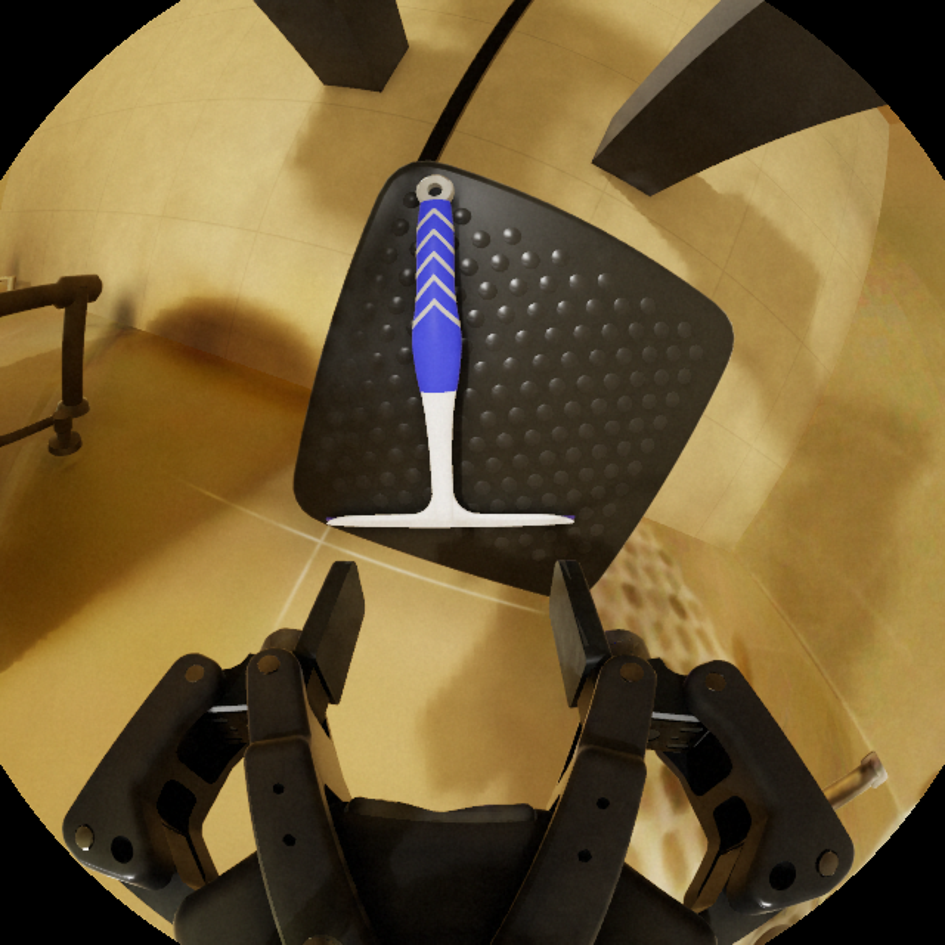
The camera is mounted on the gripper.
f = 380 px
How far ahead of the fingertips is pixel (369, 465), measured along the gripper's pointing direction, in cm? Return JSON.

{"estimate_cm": 16.0}

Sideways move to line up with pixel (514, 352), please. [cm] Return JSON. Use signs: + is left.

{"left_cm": -3.3}

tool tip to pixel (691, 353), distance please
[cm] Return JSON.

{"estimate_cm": 23.5}

